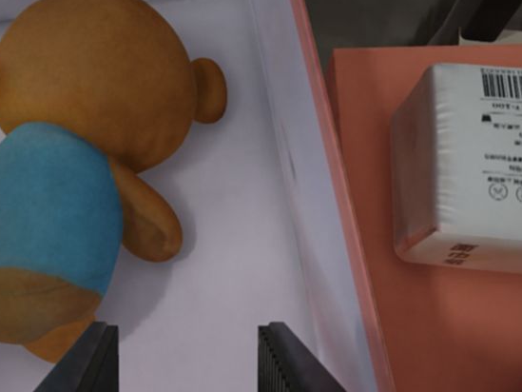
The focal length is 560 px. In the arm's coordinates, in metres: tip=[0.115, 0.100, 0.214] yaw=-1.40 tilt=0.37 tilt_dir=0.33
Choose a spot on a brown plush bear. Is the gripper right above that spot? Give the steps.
Brown plush bear: pixel (83, 79)
Where the gripper would land: (203, 368)
Offset right in the image ≈ -0.053 m
Offset up in the image ≈ 0.132 m
Image right, in the arm's axes = (cos(yaw), sin(yaw)) = (cos(-1.40), sin(-1.40)) = (0.170, -0.985)
Image up, in the arm's axes = (-sin(yaw), cos(yaw)) = (0.985, 0.170)
Move = offset right * image right + offset up * image up = -0.053 * (0.170, -0.985) + 0.132 * (0.985, 0.170) = (0.121, 0.075) m
Target = tip + move = (0.115, 0.100) + (0.121, 0.075) = (0.236, 0.175) m
Length of the move = sqrt(0.121^2 + 0.075^2) = 0.142 m
Lined up (within 0.02 m)? 0.142 >= 0.02, so no
